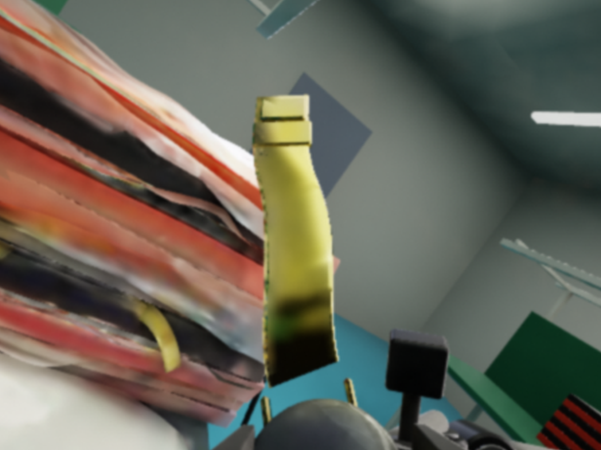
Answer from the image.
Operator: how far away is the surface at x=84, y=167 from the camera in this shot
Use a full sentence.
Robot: The z-distance from the camera to the surface at x=84, y=167 is 15.3 inches.
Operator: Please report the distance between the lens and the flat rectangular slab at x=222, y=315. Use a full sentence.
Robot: From the viewpoint of this photo, the flat rectangular slab at x=222, y=315 is 16.8 inches away.
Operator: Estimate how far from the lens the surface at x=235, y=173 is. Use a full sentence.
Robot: In this image, the depth of the surface at x=235, y=173 is roughly 15.8 inches.
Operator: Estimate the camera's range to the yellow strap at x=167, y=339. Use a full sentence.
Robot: The scene depth at the yellow strap at x=167, y=339 is 16.2 inches.
